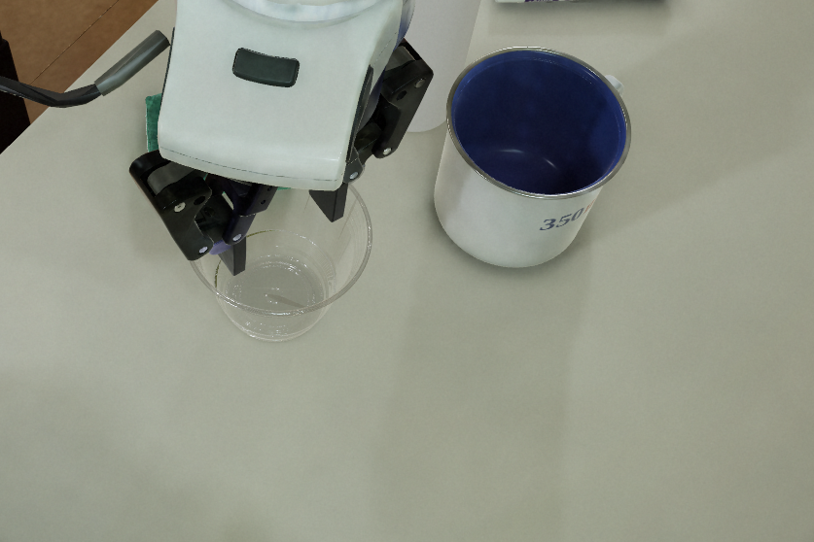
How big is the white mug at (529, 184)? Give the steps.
Real size ≈ 12.2 cm
Edges: (518, 267), (549, 48)
Apparent size = √((549 − 518)² + (267 − 48)²) = 221 px
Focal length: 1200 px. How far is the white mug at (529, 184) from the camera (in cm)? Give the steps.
Depth = focal length × real size ÷ apparent size = 1200 × 12.2 ÷ 221 = 66.2 cm
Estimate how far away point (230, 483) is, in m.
0.612
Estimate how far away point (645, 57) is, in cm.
77.3
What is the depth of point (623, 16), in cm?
78.9
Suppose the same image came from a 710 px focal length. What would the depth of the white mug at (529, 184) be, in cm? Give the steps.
Depth = focal length × real size ÷ apparent size = 710 × 12.2 ÷ 221 = 39.2 cm
